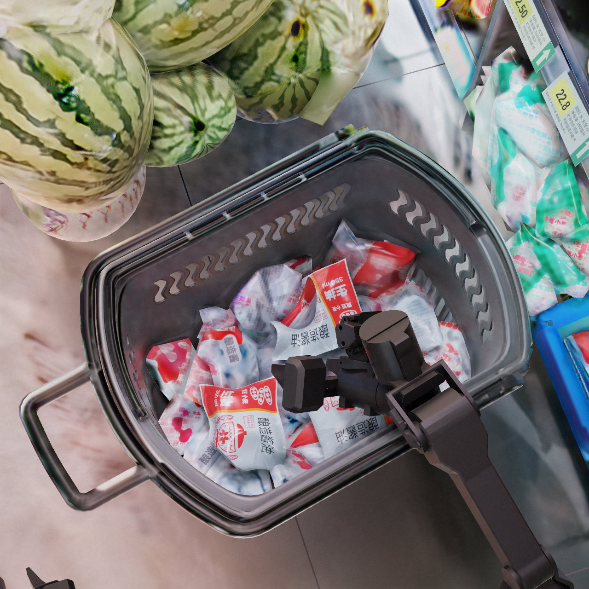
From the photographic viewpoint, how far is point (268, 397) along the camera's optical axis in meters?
1.83

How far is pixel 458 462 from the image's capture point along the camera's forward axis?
152.0 cm

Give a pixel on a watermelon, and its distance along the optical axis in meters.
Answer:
(279, 94), 1.967 meters

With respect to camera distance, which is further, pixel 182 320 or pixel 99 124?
pixel 182 320

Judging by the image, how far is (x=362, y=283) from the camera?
1926mm

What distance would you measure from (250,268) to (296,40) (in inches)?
12.62

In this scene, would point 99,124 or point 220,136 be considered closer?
point 99,124

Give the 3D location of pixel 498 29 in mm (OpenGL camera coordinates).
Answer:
(279, 363, -1961)

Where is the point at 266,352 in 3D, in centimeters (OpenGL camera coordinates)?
(-3.7, -7.6, -189.1)

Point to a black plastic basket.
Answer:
[357, 170]

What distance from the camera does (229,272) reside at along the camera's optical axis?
185.3 cm

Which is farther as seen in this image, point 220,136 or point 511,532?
point 220,136

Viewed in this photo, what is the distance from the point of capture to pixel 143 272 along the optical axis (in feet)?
5.65

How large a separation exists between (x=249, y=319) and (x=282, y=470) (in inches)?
7.84

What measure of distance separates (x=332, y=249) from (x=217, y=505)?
45.5cm

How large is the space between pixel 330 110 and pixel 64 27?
0.47m

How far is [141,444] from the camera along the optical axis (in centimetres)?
163.7

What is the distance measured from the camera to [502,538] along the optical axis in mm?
1525

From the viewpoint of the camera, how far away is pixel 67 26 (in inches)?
65.25
